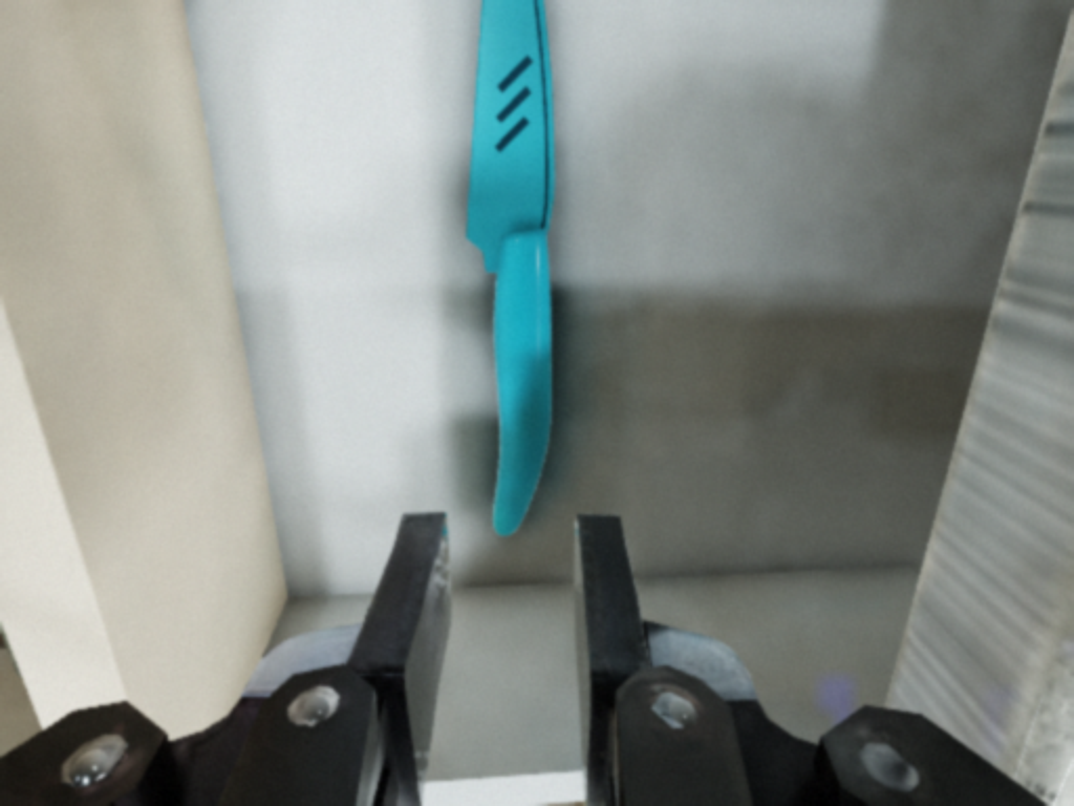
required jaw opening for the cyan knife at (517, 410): 1.7 centimetres
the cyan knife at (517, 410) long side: 9.8 centimetres
